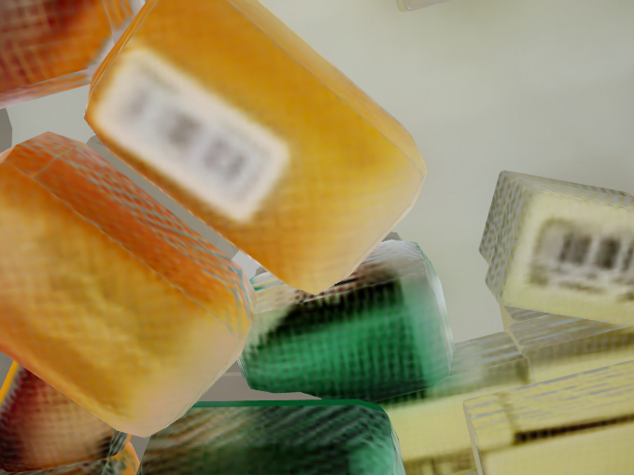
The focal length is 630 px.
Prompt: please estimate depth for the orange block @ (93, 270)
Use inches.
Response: 3 in

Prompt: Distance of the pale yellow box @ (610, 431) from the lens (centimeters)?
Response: 10 cm

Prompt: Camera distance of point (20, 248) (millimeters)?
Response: 70 mm

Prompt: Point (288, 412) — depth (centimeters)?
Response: 9 cm

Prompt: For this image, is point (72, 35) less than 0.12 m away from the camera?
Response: yes

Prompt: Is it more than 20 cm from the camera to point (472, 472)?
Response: no

